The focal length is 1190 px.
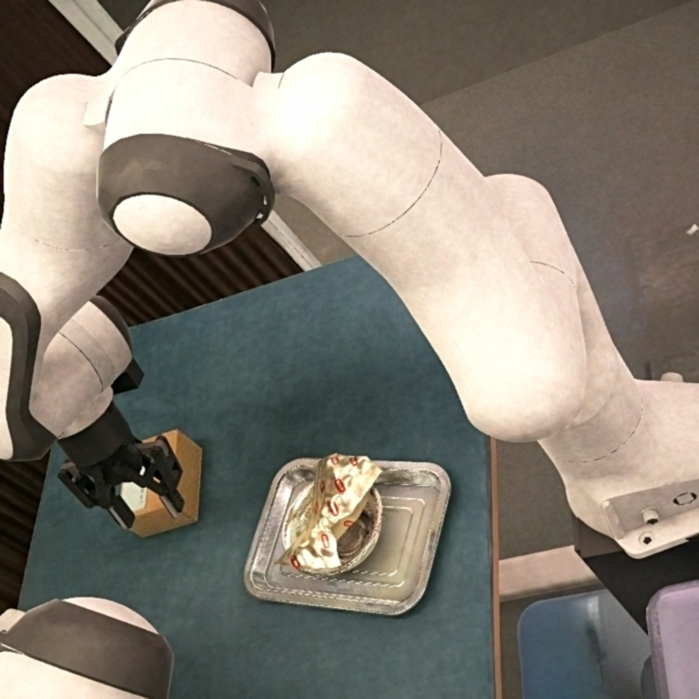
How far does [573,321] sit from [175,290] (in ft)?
4.573

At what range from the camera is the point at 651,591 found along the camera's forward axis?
1.326 meters

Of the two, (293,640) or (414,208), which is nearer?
(414,208)

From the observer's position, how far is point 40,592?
1.596 meters

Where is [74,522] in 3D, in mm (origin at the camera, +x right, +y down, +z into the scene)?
(-377, 238, 1636)

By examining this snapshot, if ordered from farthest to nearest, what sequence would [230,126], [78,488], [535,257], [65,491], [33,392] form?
1. [65,491]
2. [78,488]
3. [33,392]
4. [535,257]
5. [230,126]

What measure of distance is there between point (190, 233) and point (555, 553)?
1.396 metres

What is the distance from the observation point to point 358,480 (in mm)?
1339

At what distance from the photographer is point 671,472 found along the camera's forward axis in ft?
3.749

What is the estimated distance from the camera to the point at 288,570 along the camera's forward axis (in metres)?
1.411

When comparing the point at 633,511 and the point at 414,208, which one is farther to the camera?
the point at 633,511

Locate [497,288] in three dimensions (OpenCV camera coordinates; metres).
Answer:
(0.113, -0.047, 0.913)

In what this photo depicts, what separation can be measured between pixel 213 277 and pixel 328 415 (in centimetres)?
88.8

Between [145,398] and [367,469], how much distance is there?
477 millimetres

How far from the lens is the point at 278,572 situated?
141.8cm

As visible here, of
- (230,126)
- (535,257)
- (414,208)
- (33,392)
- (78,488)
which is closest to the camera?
(230,126)

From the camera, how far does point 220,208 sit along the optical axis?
31.33 inches

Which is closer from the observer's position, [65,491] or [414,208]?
[414,208]

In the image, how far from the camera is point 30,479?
75.36 inches

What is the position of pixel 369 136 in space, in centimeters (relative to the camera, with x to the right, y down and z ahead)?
(1.3, -14.5, 81.6)

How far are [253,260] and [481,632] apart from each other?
1316mm

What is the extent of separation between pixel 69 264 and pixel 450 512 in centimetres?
58.0

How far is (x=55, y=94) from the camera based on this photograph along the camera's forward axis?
0.865m
